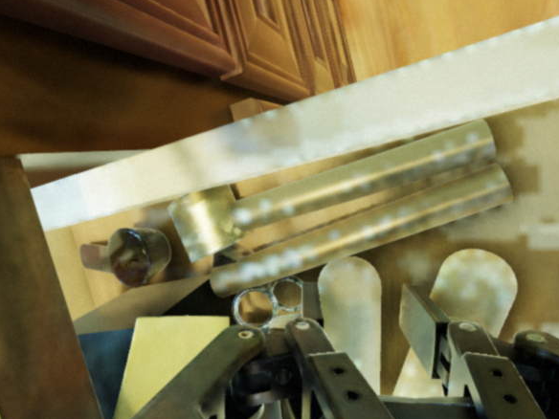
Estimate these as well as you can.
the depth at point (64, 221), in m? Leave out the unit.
0.140

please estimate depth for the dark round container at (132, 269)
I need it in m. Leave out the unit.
0.210

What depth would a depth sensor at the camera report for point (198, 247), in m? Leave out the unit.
0.168

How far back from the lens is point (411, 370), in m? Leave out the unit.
0.163

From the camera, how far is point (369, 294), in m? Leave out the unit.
0.162

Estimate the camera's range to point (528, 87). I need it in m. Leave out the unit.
0.082

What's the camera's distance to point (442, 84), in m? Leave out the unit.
0.088

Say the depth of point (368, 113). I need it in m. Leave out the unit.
0.095

